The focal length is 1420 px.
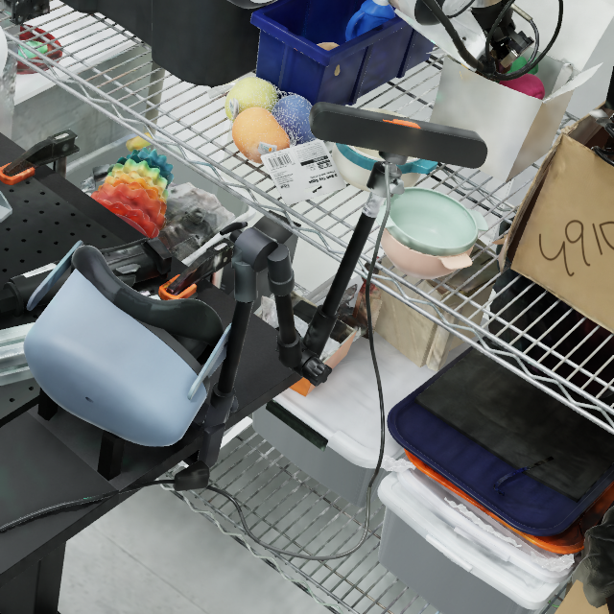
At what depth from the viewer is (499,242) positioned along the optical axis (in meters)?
1.853

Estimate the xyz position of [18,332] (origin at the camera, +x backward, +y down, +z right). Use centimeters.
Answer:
(-143.1, 2.6, -29.0)

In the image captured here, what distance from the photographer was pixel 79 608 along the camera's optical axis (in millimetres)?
2187

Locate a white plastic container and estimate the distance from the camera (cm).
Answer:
[450, 509], 204.2 cm

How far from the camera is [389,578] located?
7.704 ft

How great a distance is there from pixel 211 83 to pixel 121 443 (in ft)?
2.565

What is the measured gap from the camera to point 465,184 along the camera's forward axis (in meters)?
3.038

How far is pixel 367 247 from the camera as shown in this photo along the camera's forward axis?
3.016m

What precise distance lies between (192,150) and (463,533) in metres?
0.661

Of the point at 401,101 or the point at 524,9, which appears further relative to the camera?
the point at 401,101

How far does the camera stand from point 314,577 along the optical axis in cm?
232.1

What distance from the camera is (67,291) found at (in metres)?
1.336

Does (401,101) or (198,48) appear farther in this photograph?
(401,101)

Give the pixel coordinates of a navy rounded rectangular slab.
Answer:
(526, 498)

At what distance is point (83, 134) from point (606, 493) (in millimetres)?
1155

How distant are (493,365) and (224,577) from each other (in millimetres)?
548

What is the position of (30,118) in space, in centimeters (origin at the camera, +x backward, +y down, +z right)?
(-244.0, -32.3, -47.5)

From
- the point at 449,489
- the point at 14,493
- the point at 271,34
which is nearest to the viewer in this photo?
the point at 14,493

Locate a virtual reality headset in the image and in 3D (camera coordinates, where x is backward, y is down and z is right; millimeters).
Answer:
(160, 353), at (-1323, 43, -136)

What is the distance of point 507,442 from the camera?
2104 mm
